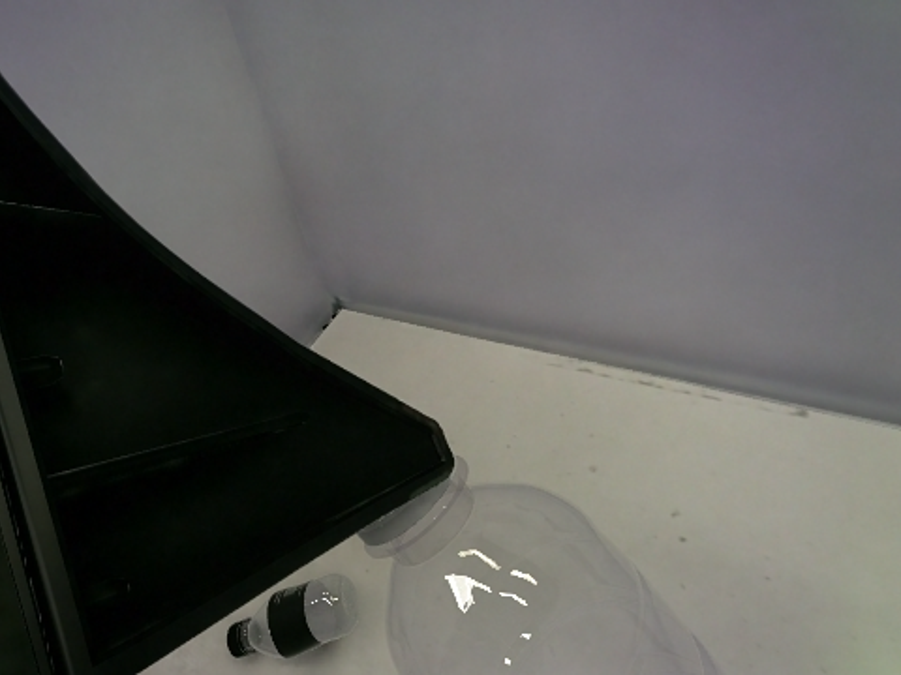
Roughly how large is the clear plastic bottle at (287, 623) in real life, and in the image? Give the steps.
True size ~ 12.7 cm
Edges: (238, 644), (356, 594)
Apparent size = sqrt((356 - 238)**2 + (644 - 594)**2) = 128 px
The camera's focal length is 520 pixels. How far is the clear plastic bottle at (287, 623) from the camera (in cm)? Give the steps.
Distance from the camera = focal length * true size / apparent size = 520 * 12.7 / 128 = 51.6 cm
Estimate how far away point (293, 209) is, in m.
0.842
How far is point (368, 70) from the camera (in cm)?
61.5
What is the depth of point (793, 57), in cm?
41.8
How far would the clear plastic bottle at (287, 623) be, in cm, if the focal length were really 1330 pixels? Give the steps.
Distance from the camera = focal length * true size / apparent size = 1330 * 12.7 / 128 = 132.0 cm
